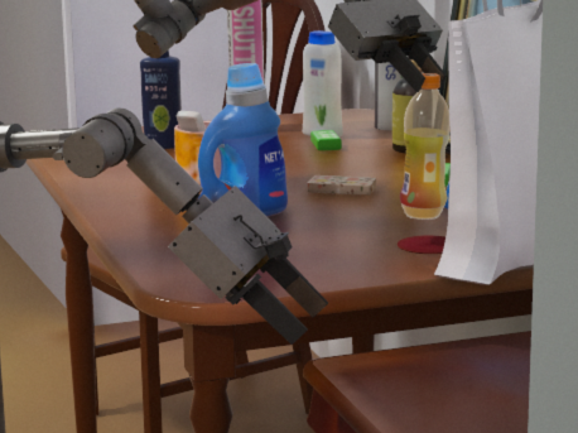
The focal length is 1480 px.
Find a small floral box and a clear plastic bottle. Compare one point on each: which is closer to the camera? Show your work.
Small floral box: at (322, 187), depth ≈ 252.6 cm
Clear plastic bottle: at (425, 169), depth ≈ 218.0 cm
Compare the depths: 218.0 < 252.6
Closer to the camera: clear plastic bottle
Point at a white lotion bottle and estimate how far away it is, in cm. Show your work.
Location: (324, 92)
Edge pixels: (303, 89), (340, 89)
Apparent size = 340 − 303 = 37 px
True size ≈ 7.6 cm
Distance = focal length × true size / apparent size = 1480 × 7.6 / 37 = 304.0 cm
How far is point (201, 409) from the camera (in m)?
2.09
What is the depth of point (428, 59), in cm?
219.1
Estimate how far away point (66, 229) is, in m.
3.02
